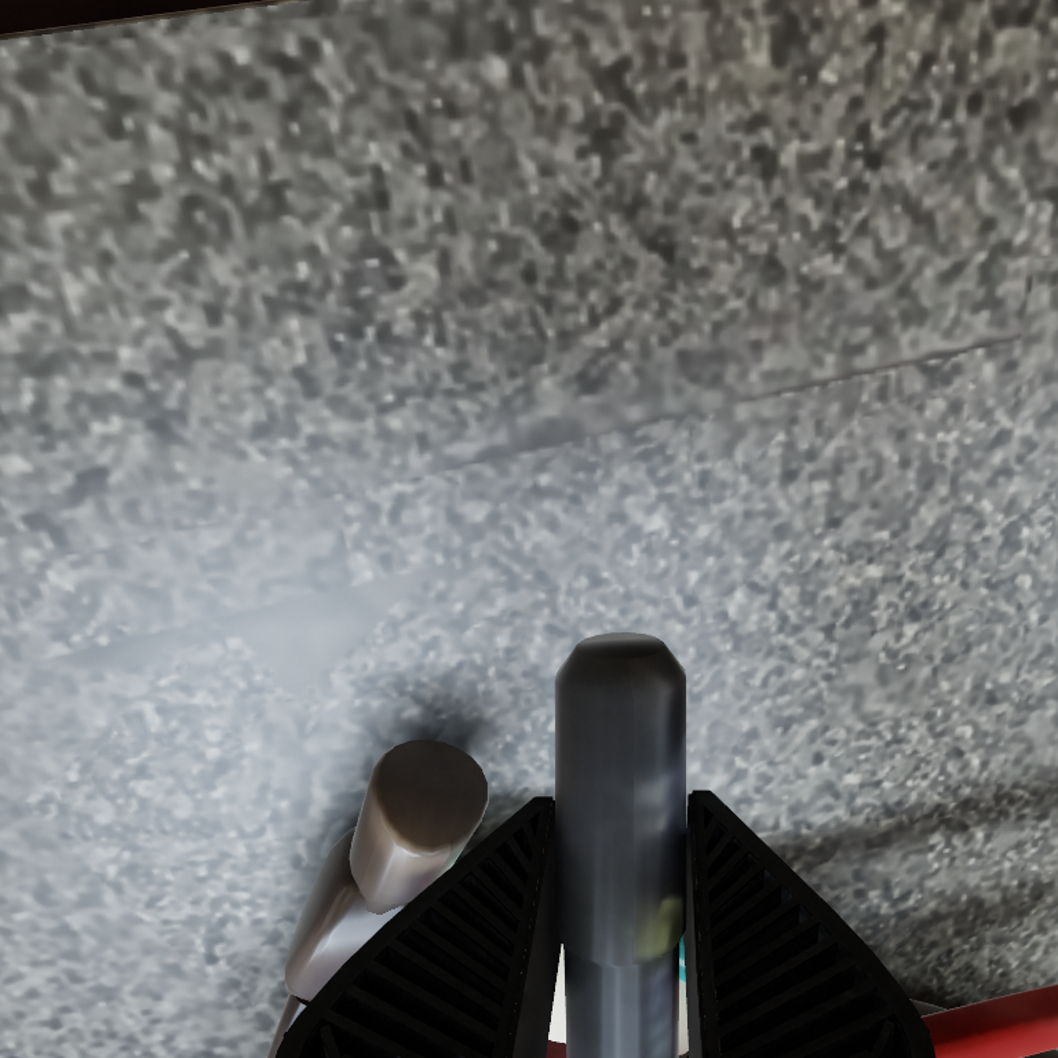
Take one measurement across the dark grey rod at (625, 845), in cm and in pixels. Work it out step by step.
True size ~ 1.8 cm
Edge pixels: (555, 845), (686, 845)
Size in pixels = 686 - 555 = 131 px
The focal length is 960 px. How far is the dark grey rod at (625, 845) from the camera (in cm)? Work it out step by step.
Distance = focal length * true size / size in pixels = 960 * 1.8 / 131 = 13.2 cm
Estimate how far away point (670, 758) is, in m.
0.127
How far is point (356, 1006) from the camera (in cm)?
10.8
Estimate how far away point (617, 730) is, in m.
0.123
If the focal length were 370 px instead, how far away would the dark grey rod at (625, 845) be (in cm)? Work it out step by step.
Distance = focal length * true size / size in pixels = 370 * 1.8 / 131 = 5.1 cm
